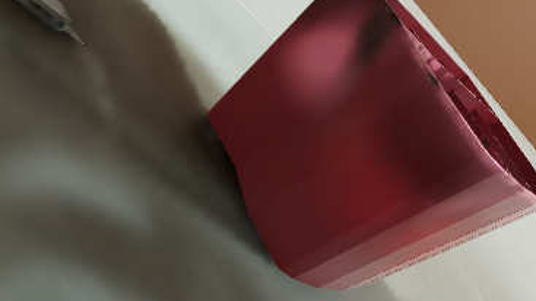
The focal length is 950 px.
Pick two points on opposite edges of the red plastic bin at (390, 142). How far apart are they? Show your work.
True size ≈ 15.8 cm
Opposite edges: (278, 38), (433, 256)
Size in the image = sqrt((433 - 278)^2 + (256 - 38)^2) = 267 px
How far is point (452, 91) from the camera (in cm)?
58.6
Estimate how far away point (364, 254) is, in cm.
52.9
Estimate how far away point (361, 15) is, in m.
0.532
